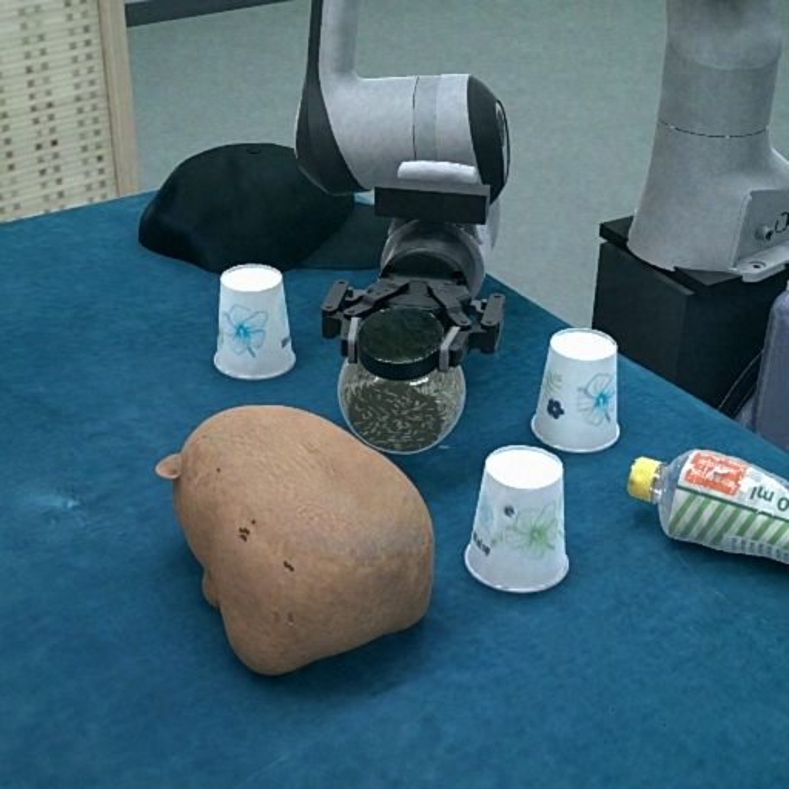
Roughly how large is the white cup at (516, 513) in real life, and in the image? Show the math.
Physical size: about 10.2 cm
Endpoints: (516, 445), (516, 593)
Size in pixels = 593 - 445 = 148 px
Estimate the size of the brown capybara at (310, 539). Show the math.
Physical size: about 17.7 cm
Endpoints: (258, 405), (353, 648)
Size in pixels = sqrt((353 - 258)^2 + (648 - 405)^2) = 261 px
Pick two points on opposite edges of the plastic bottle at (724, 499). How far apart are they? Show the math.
Physical size: about 6.7 cm
Endpoints: (714, 548), (733, 456)
Size in pixels = sqrt((733 - 714)^2 + (548 - 456)^2) = 94 px
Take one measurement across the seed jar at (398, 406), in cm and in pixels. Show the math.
Physical size: about 9.3 cm
Endpoints: (339, 401), (462, 412)
Size in pixels = sqrt((462 - 339)^2 + (412 - 401)^2) = 123 px
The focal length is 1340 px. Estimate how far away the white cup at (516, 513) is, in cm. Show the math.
Distance from the camera = focal length * physical size / size in pixels = 1340 * 10.2 / 148 = 92.4 cm
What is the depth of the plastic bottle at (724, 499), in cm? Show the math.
Distance from the camera = focal length * physical size / size in pixels = 1340 * 6.7 / 94 = 95.5 cm
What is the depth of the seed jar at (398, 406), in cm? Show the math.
Distance from the camera = focal length * physical size / size in pixels = 1340 * 9.3 / 123 = 101.3 cm
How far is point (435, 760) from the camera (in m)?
0.797
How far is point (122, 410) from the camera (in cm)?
112.6
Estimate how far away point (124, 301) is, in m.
1.297
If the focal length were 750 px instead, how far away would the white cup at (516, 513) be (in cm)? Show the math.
Distance from the camera = focal length * physical size / size in pixels = 750 * 10.2 / 148 = 51.7 cm
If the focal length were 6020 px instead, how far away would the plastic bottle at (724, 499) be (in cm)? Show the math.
Distance from the camera = focal length * physical size / size in pixels = 6020 * 6.7 / 94 = 429.1 cm
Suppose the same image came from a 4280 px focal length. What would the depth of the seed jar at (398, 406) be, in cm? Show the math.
Distance from the camera = focal length * physical size / size in pixels = 4280 * 9.3 / 123 = 323.6 cm
